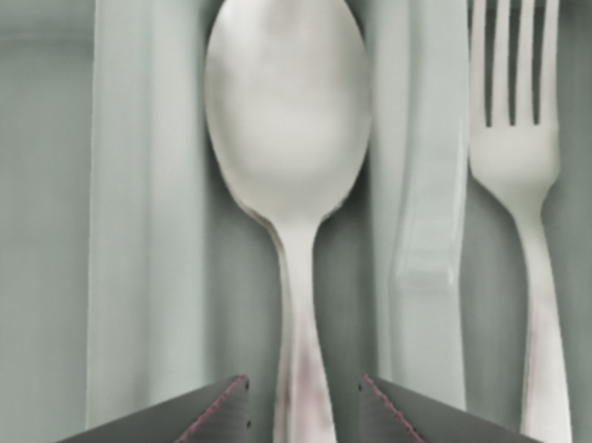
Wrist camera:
Relative to the camera, is the spot at (246, 163) nearer than the spot at (438, 420)?
=> no
Estimate how far from the lens the silver fork at (522, 169) is. Use centimeters. Reply in plain English.
=> The depth is 17.3 centimetres.
Let me know the depth of the silver spoon at (308, 60). Use centimeters. Reply in plain English.
=> Roughly 17.6 centimetres from the viewpoint.
Which one's nearer, the spot at (62, 203) or the spot at (542, 342)? Reply in plain English.
=> Closer: the spot at (542, 342)
